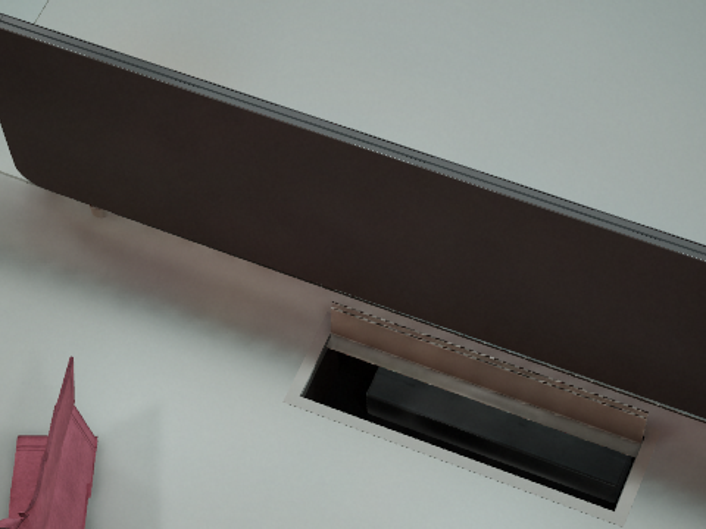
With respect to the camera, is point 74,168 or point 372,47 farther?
point 372,47

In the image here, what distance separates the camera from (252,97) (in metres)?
2.194

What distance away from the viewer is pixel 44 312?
8.106ft

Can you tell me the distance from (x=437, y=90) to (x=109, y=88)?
0.490m

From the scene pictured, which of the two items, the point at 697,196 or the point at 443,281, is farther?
the point at 697,196

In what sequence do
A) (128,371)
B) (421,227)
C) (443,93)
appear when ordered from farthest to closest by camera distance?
1. (443,93)
2. (128,371)
3. (421,227)

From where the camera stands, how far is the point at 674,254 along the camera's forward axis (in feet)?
6.836

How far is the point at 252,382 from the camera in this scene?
2413 millimetres

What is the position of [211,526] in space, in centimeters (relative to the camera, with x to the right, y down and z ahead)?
(-15.3, 28.2, 232.8)

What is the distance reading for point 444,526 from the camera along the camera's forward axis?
91.17 inches

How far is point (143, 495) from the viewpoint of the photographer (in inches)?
92.52

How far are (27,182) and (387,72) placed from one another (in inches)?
17.78

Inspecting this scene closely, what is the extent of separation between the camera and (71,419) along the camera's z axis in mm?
2321

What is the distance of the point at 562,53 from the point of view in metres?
2.618

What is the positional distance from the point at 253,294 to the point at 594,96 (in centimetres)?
48.0

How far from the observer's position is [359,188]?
2.227 metres

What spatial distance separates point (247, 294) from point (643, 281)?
0.520m

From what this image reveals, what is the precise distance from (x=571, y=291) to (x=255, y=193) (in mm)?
361

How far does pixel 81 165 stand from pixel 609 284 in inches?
25.00

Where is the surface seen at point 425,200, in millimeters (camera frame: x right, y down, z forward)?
(74, -65, 2192)

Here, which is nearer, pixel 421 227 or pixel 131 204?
pixel 421 227

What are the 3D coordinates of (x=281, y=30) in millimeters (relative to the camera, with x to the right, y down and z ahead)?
(-88, -288, 2655)

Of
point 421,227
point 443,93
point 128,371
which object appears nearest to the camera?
point 421,227
